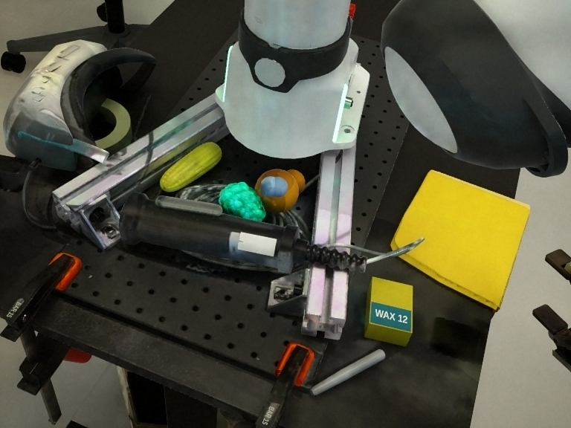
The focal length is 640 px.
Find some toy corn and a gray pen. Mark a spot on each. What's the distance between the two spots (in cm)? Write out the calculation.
Toy corn: at (172, 178), depth ≈ 74.5 cm
Gray pen: at (320, 388), depth ≈ 62.0 cm
Gap across the image ≈ 26.8 cm
Depth gap = 74.5 - 62.0 = 12.5 cm
Straight-line distance = √(gap across the image² + depth gap²) = √(26.8² + 12.5²) = 29.6 cm
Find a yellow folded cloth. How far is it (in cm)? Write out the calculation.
Position in the image: (453, 207)
Edges: (400, 221), (514, 263)
Size in the image = √((514 - 400)² + (263 - 221)²) = 121 px
Physical size ≈ 14.1 cm
Distance from the camera = focal length × physical size / size in the image = 640 × 14.1 / 121 = 74.6 cm
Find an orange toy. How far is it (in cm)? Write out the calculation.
Position in the image: (275, 198)
Edges: (279, 169), (279, 212)
Size in the image = 212 - 169 = 43 px
Physical size ≈ 5.0 cm
Distance from the camera = focal length × physical size / size in the image = 640 × 5.0 / 43 = 74.4 cm
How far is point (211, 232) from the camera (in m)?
0.662
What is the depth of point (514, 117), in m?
0.299
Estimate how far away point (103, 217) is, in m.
0.703
